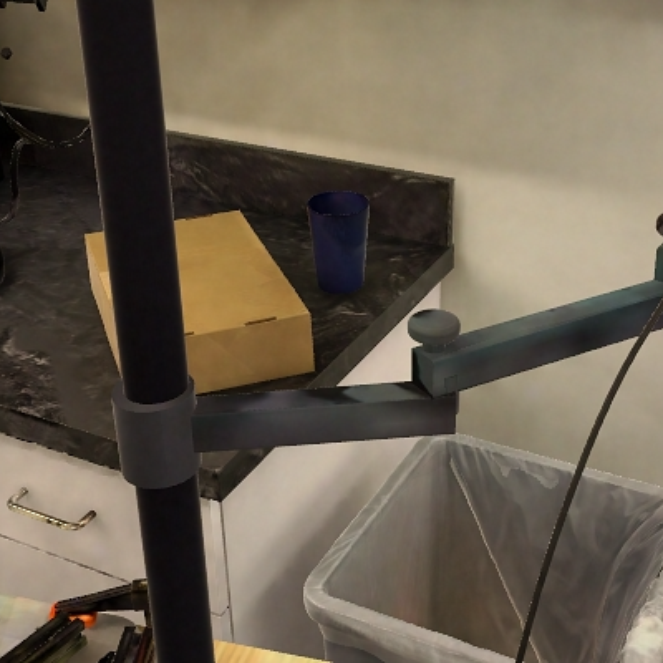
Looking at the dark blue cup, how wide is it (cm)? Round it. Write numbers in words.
Seven centimetres
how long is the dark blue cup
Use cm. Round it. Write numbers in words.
Fourteen centimetres
